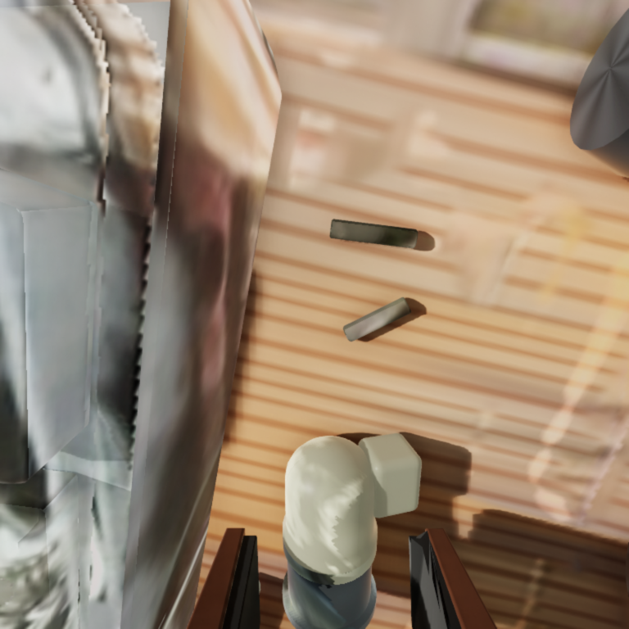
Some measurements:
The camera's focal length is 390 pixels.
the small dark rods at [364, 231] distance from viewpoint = 7.9 centimeters
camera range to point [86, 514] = 11.2 centimeters
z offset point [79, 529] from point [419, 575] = 2.7 centimeters
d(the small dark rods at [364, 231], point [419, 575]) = 7.7 centimeters
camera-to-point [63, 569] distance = 10.9 centimeters
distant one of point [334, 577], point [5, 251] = Point [334, 577]
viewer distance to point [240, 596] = 7.4 centimeters
